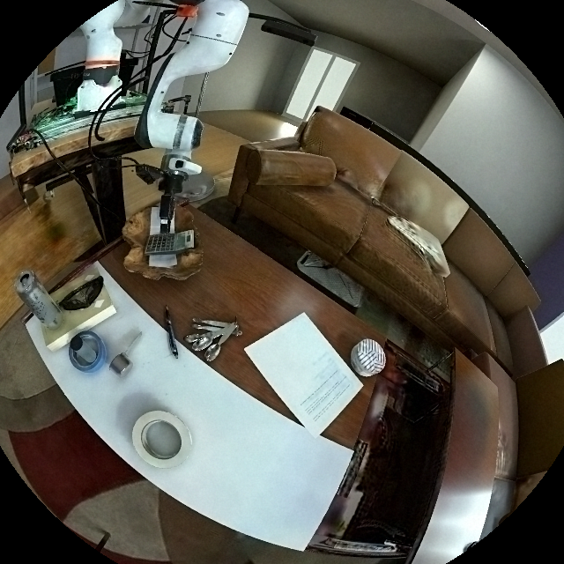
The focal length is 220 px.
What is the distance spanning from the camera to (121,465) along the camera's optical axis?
45.4cm

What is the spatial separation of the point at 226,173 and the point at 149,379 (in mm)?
1816

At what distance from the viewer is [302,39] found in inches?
15.50

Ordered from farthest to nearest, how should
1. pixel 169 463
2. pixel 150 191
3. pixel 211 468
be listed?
pixel 150 191 → pixel 211 468 → pixel 169 463

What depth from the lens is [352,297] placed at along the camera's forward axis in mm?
1330

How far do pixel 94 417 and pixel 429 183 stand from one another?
188.1 centimetres

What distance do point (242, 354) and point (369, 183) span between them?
1335 mm

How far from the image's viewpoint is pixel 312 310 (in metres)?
0.661

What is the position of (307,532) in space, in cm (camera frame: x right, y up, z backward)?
(5.5, -55.1, -26.8)

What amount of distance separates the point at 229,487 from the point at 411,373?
66.7 cm

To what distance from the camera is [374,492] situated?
494 millimetres

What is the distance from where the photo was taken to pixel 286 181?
3.342ft

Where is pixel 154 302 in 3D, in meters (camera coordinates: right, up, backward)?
(-0.319, -0.052, -0.500)

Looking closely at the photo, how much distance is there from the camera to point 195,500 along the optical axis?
0.870 feet

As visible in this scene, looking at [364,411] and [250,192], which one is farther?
[250,192]

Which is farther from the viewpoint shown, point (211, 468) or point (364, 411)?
point (364, 411)

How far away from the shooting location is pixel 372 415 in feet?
2.265
